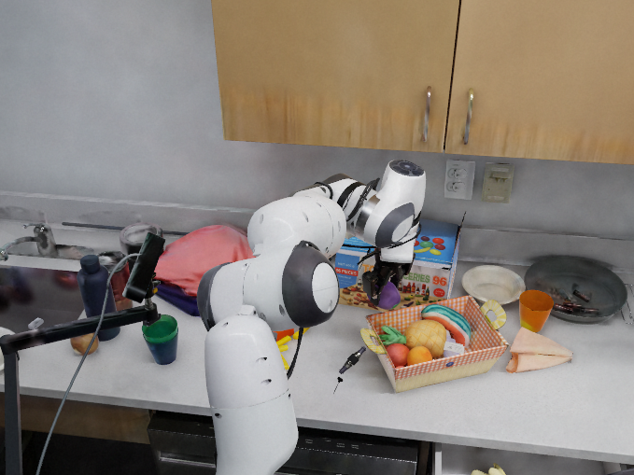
| estimated depth of the purple plush at pixel (390,293) | 1.56 m. |
| the checkered basket at pixel (479,353) depth (from camera) | 1.54 m. |
| measured depth of the spot at (108,225) | 2.09 m. |
| camera depth of the spot at (159,381) | 1.61 m. |
| the spot at (369,405) vs the spot at (97,239) farther | The spot at (97,239). |
